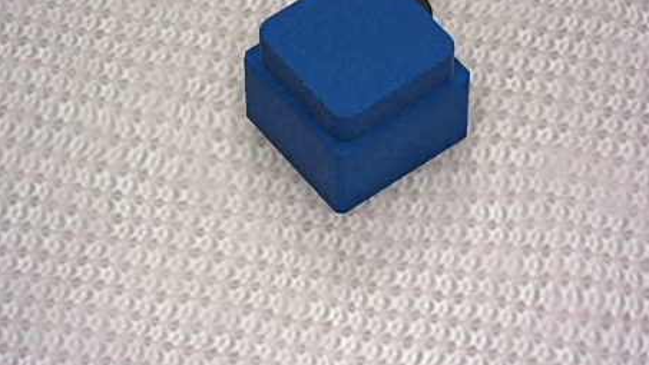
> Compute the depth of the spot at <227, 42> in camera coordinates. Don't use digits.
Four feet
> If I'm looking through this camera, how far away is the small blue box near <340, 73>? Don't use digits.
Four feet
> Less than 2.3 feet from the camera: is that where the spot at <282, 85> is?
No
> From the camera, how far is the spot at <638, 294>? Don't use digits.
Four feet
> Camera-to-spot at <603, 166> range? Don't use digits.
Four feet
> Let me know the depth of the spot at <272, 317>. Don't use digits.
Four feet
